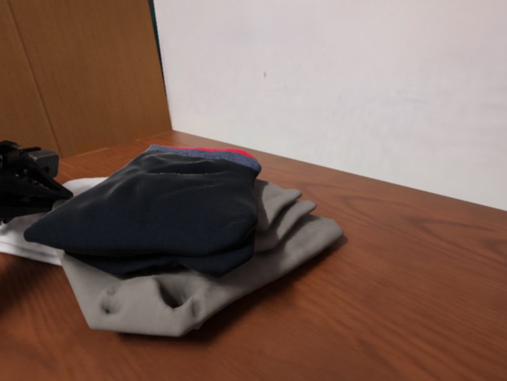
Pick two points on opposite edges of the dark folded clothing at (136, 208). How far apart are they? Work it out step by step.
Actual span ≈ 19.6 cm
Edge pixels: (59, 205), (258, 215)
Span in the image = √((258 - 59)² + (215 - 205)²) = 199 px
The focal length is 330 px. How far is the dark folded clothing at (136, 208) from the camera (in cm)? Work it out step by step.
Distance = focal length × actual span / span in the image = 330 × 19.6 / 199 = 32.5 cm
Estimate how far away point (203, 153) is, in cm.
43.5
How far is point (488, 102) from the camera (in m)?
0.456
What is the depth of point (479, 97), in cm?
46.1
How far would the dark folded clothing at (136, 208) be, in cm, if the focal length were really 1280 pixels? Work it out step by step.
Distance = focal length × actual span / span in the image = 1280 × 19.6 / 199 = 126.1 cm
